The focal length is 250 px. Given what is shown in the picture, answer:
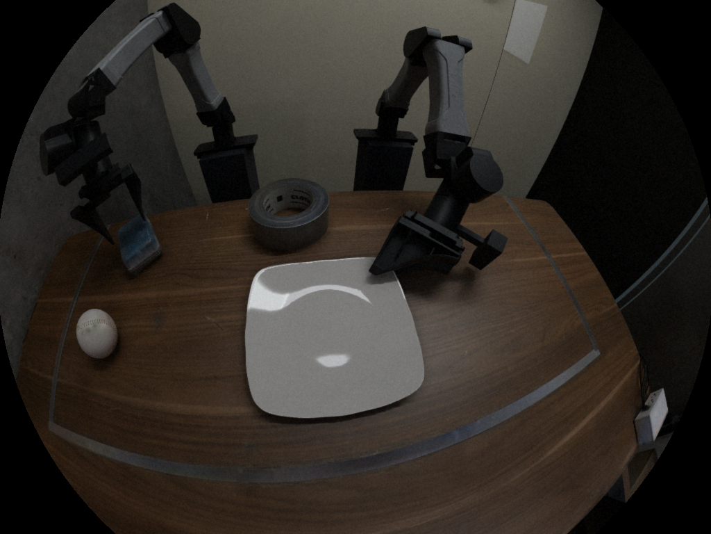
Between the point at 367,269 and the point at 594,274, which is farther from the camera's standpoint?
the point at 594,274

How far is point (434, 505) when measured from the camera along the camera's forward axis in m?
0.18

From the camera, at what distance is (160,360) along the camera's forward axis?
25.0cm

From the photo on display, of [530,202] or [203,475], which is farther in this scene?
[530,202]

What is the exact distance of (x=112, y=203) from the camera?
0.56m

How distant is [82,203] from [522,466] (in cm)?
118.6

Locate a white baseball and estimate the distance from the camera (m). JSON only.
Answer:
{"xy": [96, 331], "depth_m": 0.194}

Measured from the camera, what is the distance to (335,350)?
0.954ft

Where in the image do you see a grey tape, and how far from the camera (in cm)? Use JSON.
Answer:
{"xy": [264, 227], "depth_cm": 34.9}

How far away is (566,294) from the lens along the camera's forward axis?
385 millimetres

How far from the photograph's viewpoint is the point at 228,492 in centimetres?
16.8

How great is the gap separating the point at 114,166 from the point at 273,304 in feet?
1.08

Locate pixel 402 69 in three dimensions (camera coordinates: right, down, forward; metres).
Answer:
(0.109, -0.461, 0.441)

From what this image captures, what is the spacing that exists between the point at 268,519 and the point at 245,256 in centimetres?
37.1

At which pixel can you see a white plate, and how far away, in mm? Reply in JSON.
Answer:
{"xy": [298, 333], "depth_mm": 300}

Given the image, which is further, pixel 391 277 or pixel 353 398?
pixel 391 277

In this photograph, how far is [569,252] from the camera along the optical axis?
1.549 feet

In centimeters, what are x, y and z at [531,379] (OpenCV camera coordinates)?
(26.5, 16.9, 27.9)

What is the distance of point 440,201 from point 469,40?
1.047ft

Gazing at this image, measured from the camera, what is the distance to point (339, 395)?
0.25 m
